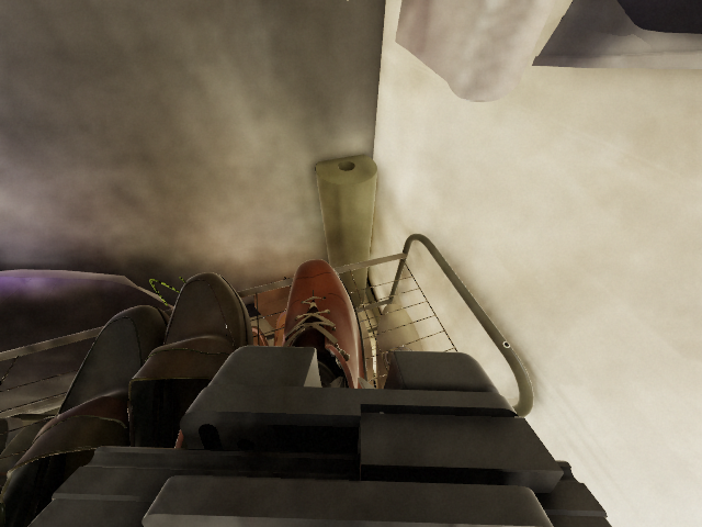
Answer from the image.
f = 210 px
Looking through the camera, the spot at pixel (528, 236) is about 20.2cm away.
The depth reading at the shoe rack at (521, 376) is 22.4cm.
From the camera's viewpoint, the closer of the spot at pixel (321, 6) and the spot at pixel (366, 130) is the spot at pixel (321, 6).
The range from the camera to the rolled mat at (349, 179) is 44.4cm.
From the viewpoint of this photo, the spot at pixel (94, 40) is 27.2cm away.
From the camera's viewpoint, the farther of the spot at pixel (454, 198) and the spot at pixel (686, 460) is the spot at pixel (454, 198).
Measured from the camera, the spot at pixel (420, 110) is 31.0cm away.
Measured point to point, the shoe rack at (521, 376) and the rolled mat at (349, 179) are 41.4cm apart.
